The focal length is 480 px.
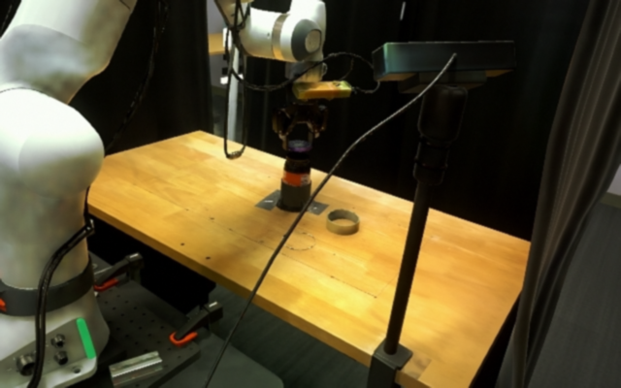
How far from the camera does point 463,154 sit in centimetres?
149.0

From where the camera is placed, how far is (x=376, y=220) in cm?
123.7

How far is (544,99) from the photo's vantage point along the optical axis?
131.1 cm

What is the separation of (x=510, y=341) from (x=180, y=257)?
2.197ft

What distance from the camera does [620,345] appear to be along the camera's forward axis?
7.122 ft

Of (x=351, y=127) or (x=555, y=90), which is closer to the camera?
(x=555, y=90)

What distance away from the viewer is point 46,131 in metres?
0.50

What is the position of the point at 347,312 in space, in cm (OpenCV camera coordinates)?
(6.9, 22.0, 89.8)

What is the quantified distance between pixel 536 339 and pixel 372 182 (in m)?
0.68

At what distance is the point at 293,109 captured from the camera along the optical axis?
3.805ft

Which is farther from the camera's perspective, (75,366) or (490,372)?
(490,372)

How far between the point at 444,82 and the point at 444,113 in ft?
0.12

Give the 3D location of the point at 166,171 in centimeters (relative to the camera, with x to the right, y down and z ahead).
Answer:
(-42.2, -6.7, 141.9)

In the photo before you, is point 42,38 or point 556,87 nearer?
point 42,38

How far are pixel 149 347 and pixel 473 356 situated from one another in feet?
1.77

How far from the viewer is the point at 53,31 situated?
542 mm

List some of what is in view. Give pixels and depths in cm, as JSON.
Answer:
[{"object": "beige tape roll", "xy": [333, 213], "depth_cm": 121.0}, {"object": "black holder", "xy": [297, 197], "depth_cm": 123.9}, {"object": "jar", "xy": [300, 174], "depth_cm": 121.9}]

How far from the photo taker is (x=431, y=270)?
3.439 ft
